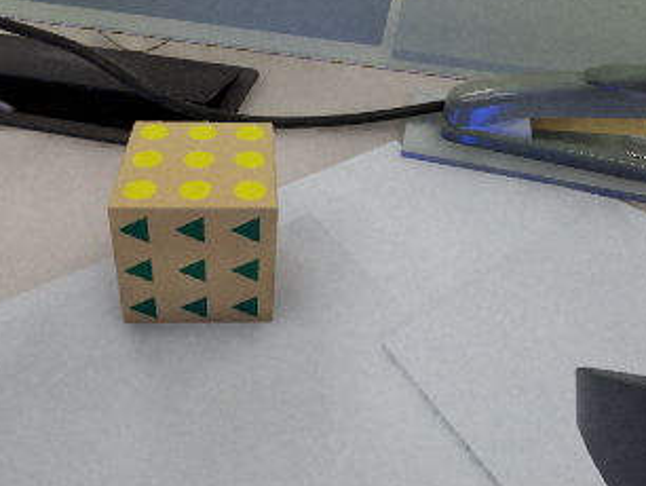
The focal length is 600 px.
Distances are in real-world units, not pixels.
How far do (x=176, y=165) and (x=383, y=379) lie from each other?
107 millimetres

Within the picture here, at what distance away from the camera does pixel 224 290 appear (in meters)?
0.227

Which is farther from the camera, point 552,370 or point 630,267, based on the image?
point 630,267

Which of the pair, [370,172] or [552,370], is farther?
[370,172]

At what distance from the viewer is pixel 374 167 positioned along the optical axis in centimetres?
32.7

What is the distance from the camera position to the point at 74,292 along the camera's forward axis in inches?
9.60

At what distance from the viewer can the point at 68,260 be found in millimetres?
258

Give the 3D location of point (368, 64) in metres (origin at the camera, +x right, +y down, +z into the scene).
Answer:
(0.033, -0.132, 0.430)

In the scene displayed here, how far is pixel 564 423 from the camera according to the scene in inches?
8.63

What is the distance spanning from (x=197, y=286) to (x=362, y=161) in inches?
5.52

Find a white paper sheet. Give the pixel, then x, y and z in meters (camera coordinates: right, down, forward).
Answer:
(389, 199), at (0.033, -0.023, 0.307)

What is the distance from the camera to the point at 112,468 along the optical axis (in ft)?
0.640

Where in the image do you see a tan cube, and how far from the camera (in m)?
(222, 193), 0.207 m

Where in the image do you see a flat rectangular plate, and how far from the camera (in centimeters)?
[419, 142], 34.2 centimeters

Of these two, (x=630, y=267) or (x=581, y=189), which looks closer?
(x=630, y=267)

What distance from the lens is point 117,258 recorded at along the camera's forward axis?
0.211m

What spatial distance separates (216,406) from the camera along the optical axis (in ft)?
0.700

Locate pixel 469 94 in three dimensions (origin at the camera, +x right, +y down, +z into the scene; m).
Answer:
(0.081, -0.084, 0.330)

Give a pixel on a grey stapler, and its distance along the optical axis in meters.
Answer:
(636, 96), 0.303 meters

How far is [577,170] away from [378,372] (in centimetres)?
17.9

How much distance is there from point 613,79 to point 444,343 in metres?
0.170
